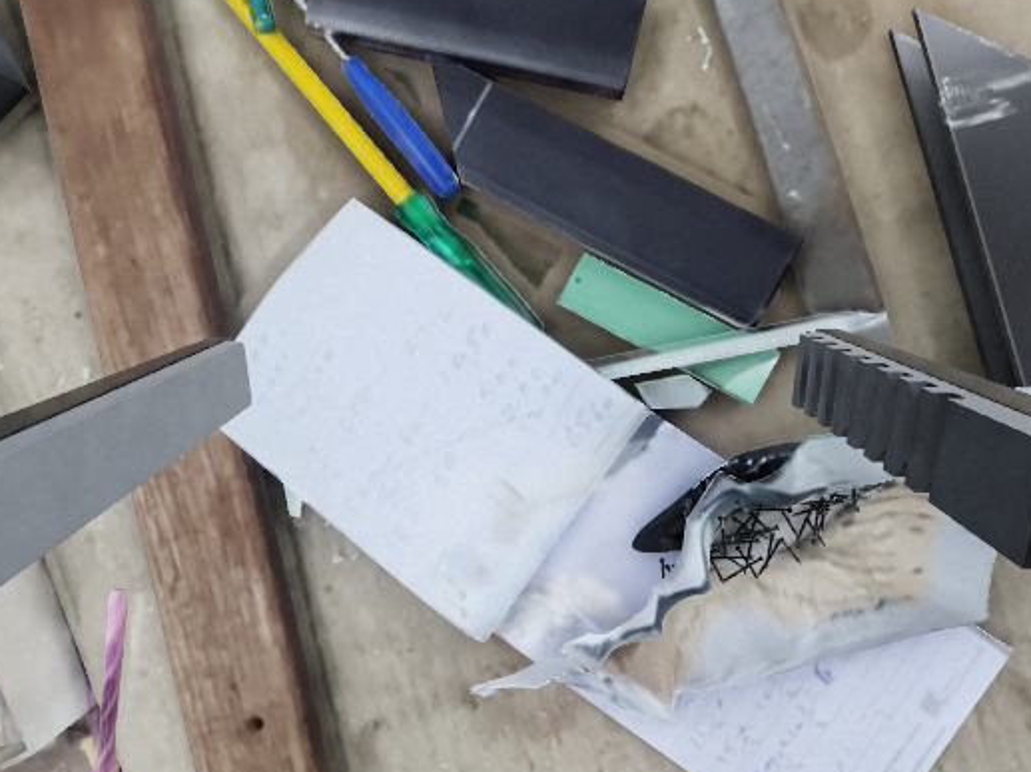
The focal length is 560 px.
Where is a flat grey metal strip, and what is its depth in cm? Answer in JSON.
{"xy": [824, 200], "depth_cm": 21.7}
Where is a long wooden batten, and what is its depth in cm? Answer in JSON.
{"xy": [110, 122], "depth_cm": 22.7}
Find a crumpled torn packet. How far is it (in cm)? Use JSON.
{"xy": [900, 575], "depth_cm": 19.4}
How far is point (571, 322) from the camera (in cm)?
22.8
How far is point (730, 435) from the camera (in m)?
0.224
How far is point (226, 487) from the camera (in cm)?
22.2
